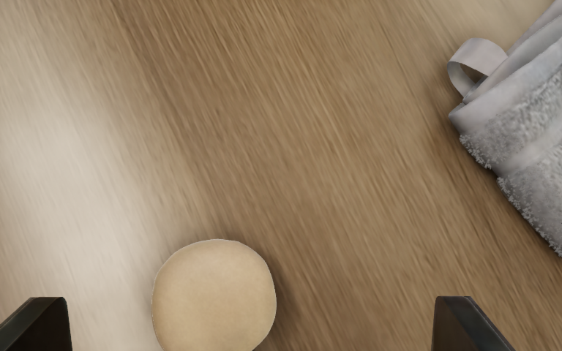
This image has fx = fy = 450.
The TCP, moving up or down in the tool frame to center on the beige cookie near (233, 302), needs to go three centimetres down.
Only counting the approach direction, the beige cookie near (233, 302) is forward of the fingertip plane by five centimetres.
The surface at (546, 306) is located sixteen centimetres from the end effector's fingertips.
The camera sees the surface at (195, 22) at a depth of twenty-three centimetres.
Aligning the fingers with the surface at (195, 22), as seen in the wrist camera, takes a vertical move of eight centimetres up.
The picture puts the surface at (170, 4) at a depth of twenty-four centimetres.
